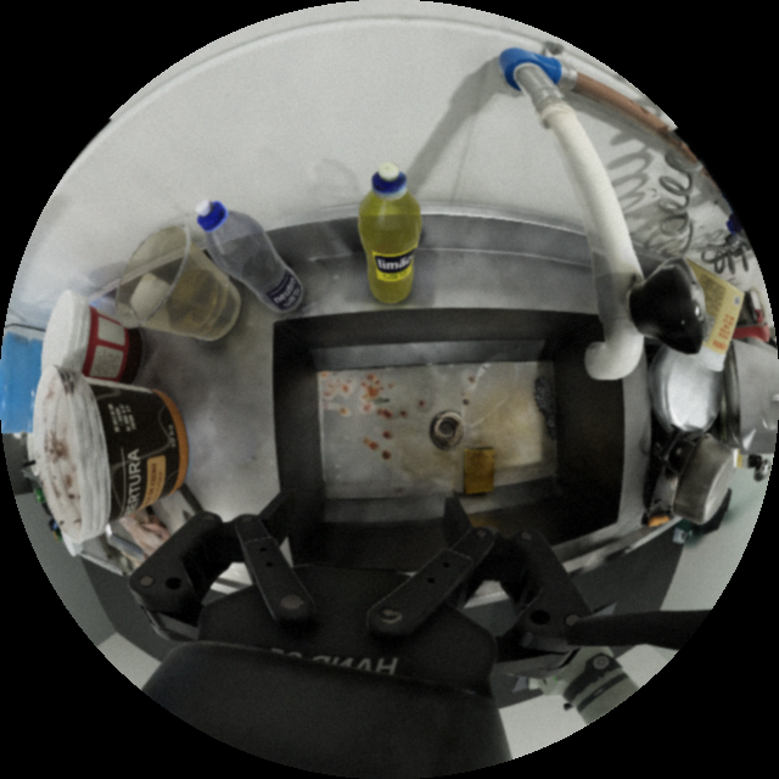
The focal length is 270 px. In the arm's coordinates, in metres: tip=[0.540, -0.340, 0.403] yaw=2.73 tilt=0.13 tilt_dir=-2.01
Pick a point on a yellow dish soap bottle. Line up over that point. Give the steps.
Yellow dish soap bottle: pixel (379, 222)
Where the gripper would land: (386, 433)
Offset right in the picture ≈ -0.003 m
Offset up in the picture ≈ 0.208 m
Picture right, in the arm's axes = (cos(yaw), sin(yaw)) = (cos(2.73), sin(2.73)) = (-0.916, 0.400)
Picture up, in the arm's axes = (-sin(yaw), cos(yaw)) = (-0.400, -0.916)
Move = offset right · picture right + offset up · picture up = -0.003 · (-0.916, 0.400) + 0.208 · (-0.400, -0.916) = (-0.080, -0.192) m
Goal = tip + move = (0.540, -0.340) + (-0.080, -0.192) = (0.460, -0.532) m
Distance to move = √((-0.080)² + (-0.192)²) = 0.208 m
Already lined up (within 0.02 m)? 0.208 ≥ 0.02, so no
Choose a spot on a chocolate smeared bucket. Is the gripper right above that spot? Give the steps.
Chocolate smeared bucket: pixel (102, 443)
Where the gripper would land: (386, 433)
Offset right in the picture ≈ -0.310 m
Offset up in the picture ≈ 0.000 m
Picture right, in the arm's axes = (cos(yaw), sin(yaw)) = (cos(2.73), sin(2.73)) = (-0.916, 0.400)
Picture up, in the arm's axes = (-sin(yaw), cos(yaw)) = (-0.400, -0.916)
Move = offset right · picture right + offset up · picture up = -0.310 · (-0.916, 0.400) + 0.000 · (-0.400, -0.916) = (0.284, -0.124) m
Goal = tip + move = (0.540, -0.340) + (0.284, -0.124) = (0.824, -0.464) m
Distance to move = √(0.284² + (-0.124)²) = 0.310 m
Lined up (within 0.02 m)? 0.310 ≥ 0.02, so no
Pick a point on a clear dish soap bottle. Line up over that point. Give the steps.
Clear dish soap bottle: pixel (229, 229)
Where the gripper would land: (386, 433)
Offset right in the picture ≈ -0.137 m
Offset up in the picture ≈ 0.208 m
Picture right, in the arm's axes = (cos(yaw), sin(yaw)) = (cos(2.73), sin(2.73)) = (-0.916, 0.400)
Picture up, in the arm's axes = (-sin(yaw), cos(yaw)) = (-0.400, -0.916)
Move = offset right · picture right + offset up · picture up = -0.137 · (-0.916, 0.400) + 0.208 · (-0.400, -0.916) = (0.042, -0.245) m
Goal = tip + move = (0.540, -0.340) + (0.042, -0.245) = (0.582, -0.585) m
Distance to move = √(0.042² + (-0.245)²) = 0.249 m
Already lined up (within 0.02 m)? 0.249 ≥ 0.02, so no
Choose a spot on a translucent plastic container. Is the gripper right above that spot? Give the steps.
Translucent plastic container: pixel (168, 253)
Where the gripper would land: (386, 433)
Offset right in the picture ≈ -0.311 m
Offset up in the picture ≈ 0.259 m
Picture right, in the arm's axes = (cos(yaw), sin(yaw)) = (cos(2.73), sin(2.73)) = (-0.916, 0.400)
Picture up, in the arm's axes = (-sin(yaw), cos(yaw)) = (-0.400, -0.916)
Move = offset right · picture right + offset up · picture up = -0.311 · (-0.916, 0.400) + 0.259 · (-0.400, -0.916) = (0.181, -0.362) m
Goal = tip + move = (0.540, -0.340) + (0.181, -0.362) = (0.721, -0.702) m
Distance to move = √(0.181² + (-0.362)²) = 0.405 m
Lined up (within 0.02 m)? 0.405 ≥ 0.02, so no
